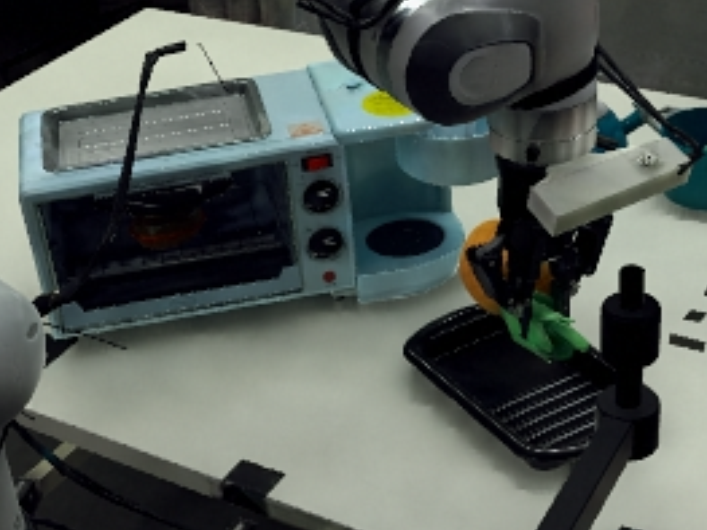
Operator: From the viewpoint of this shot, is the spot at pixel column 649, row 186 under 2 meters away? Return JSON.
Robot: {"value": true}
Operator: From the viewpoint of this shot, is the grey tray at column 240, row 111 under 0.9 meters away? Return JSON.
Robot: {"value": false}
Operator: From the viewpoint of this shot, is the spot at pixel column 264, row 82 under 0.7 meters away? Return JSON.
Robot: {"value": false}
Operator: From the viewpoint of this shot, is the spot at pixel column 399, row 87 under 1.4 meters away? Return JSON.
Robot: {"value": true}
